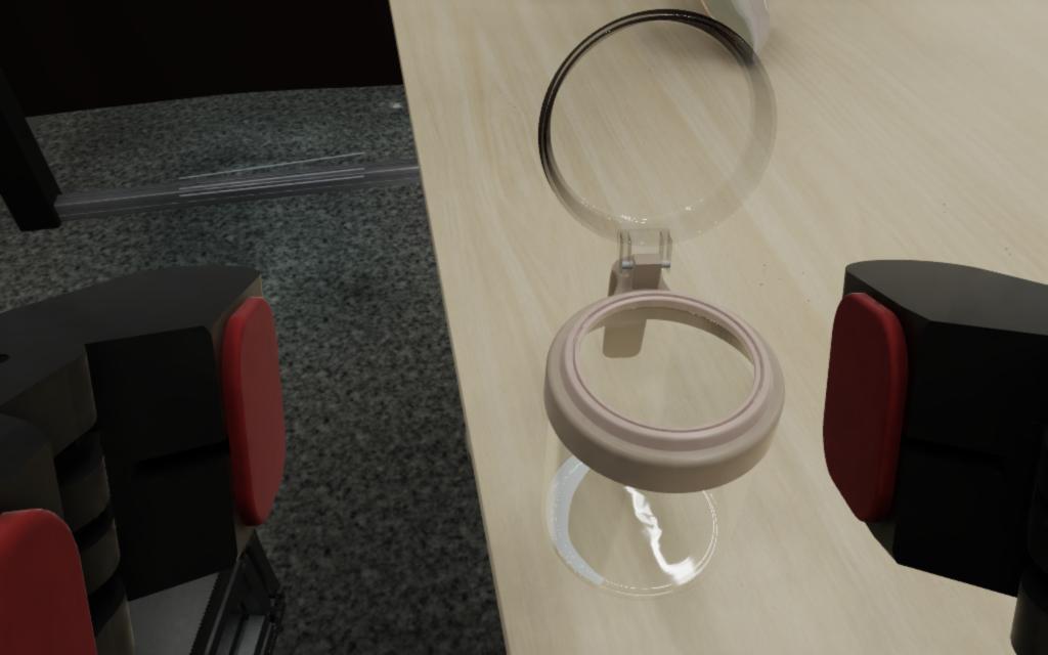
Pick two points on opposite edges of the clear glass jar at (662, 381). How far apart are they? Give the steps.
Real span ≈ 20.4 cm
Edge pixels: (659, 9), (664, 599)
Span in the image = √((664 − 659)² + (599 − 9)²) = 590 px
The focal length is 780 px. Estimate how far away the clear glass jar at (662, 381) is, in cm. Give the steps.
Depth = focal length × real span / span in the image = 780 × 20.4 / 590 = 27.0 cm
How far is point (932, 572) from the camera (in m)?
0.12
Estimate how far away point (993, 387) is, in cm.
10.5
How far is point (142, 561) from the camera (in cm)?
11.0
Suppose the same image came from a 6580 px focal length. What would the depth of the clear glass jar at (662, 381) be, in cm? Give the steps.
Depth = focal length × real span / span in the image = 6580 × 20.4 / 590 = 227.5 cm
